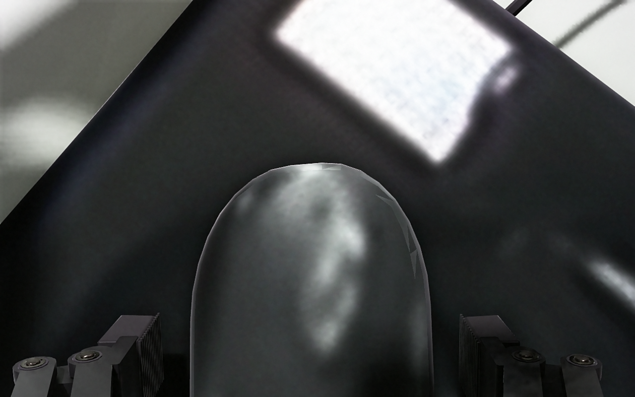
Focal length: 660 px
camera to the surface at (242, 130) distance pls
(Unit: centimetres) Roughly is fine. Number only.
18
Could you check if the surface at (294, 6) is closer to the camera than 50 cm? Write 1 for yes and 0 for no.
1
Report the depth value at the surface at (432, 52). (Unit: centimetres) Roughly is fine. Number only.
19
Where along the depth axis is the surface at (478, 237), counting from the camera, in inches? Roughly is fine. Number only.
7
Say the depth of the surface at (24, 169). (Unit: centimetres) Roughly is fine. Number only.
23
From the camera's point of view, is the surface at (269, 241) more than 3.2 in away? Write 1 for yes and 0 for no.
1
